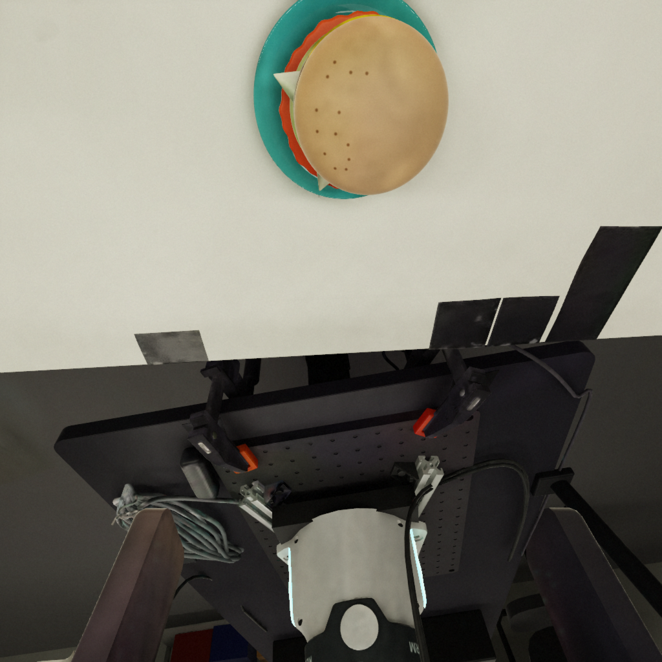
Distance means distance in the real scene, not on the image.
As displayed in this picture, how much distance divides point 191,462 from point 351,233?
1.010 feet

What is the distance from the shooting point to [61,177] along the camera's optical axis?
230mm

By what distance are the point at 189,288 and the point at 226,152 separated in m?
0.100

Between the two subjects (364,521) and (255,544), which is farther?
(255,544)

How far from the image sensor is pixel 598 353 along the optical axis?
152.3 centimetres

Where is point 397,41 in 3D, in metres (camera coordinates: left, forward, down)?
(-0.025, 0.149, -0.110)

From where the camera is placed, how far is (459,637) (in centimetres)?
85.6

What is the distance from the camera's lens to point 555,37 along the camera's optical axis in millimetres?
207

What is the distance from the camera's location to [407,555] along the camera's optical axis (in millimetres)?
364

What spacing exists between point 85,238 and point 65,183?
0.035 m

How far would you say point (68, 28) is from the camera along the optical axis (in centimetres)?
18.8

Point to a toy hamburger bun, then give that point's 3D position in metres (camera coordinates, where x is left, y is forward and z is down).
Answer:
(352, 110), at (-0.009, 0.155, -0.087)

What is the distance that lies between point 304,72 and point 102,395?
156.6 cm

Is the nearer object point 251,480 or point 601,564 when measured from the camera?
point 601,564

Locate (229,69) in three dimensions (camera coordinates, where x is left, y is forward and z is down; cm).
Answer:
(5.2, 20.4, -13.6)

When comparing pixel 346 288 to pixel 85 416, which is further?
pixel 85 416

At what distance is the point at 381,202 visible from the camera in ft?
0.837

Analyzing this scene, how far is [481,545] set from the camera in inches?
26.71
